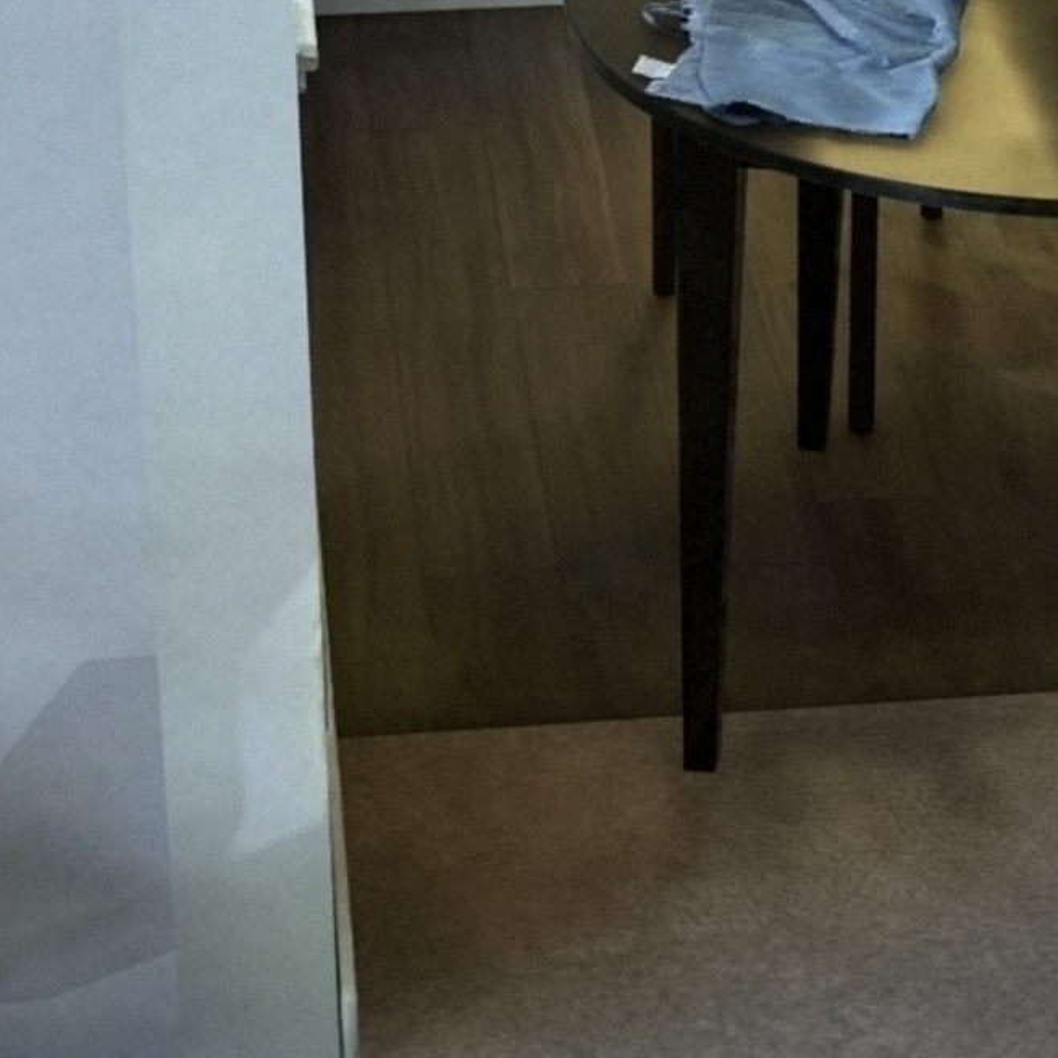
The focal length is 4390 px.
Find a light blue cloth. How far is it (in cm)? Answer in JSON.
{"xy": [787, 58], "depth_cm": 422.2}
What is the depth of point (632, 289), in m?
5.510
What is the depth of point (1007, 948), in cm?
421.6
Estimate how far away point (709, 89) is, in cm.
416.6
